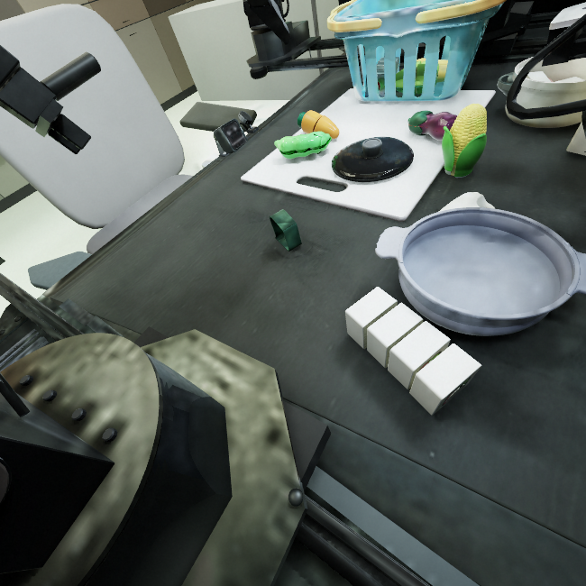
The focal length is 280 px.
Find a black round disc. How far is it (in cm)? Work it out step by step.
Pixel: (357, 160)
Edge pixels: (331, 167), (412, 151)
Span in pixels = sqrt((412 - 331)**2 + (167 - 151)**2) = 83 px
Real span ~ 11.4 cm
Distance from the camera = focal length * real span / span in pixels = 280 * 11.4 / 83 = 38.5 cm
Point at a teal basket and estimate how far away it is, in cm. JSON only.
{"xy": [369, 21], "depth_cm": 42.3}
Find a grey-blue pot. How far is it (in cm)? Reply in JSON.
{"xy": [476, 258], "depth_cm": 26.5}
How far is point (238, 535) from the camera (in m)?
0.148
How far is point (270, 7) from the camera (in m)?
0.188
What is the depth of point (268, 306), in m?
0.295
